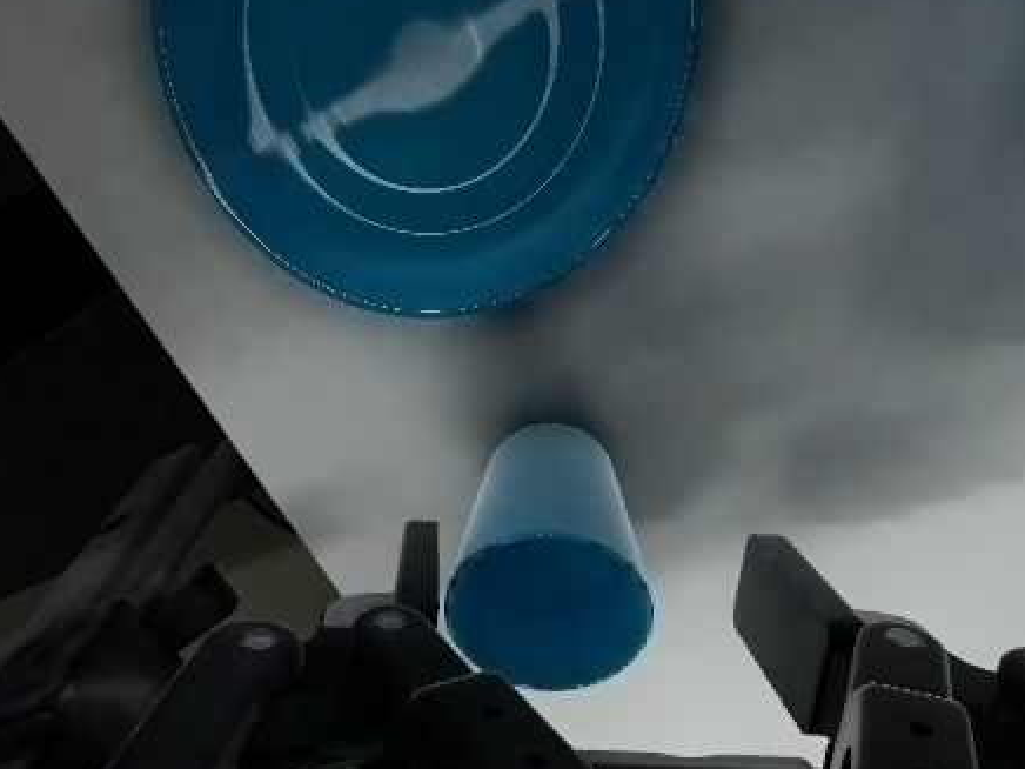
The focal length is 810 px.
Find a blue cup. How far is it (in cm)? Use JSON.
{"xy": [511, 617], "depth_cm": 18.3}
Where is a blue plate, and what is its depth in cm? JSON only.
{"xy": [379, 22], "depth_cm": 15.1}
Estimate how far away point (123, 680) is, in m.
0.184
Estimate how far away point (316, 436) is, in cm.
20.6
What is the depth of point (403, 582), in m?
0.136
